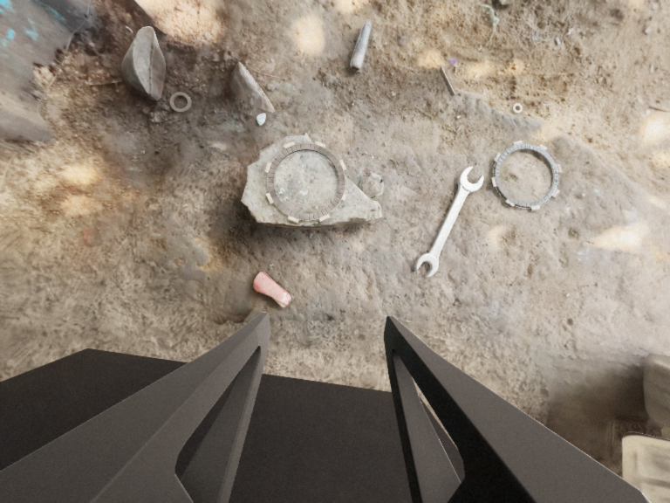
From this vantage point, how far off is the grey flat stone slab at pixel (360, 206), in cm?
I'd estimate 33.2 cm.

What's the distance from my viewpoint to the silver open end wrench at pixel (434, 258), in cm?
37.3 cm from the camera.

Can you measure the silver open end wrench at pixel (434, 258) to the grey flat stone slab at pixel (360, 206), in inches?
Close to 6.3 in.

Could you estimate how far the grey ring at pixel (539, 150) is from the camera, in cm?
Estimated at 38.4 cm.

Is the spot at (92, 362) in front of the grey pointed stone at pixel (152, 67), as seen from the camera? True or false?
true

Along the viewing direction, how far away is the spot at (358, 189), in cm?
33.2 cm.

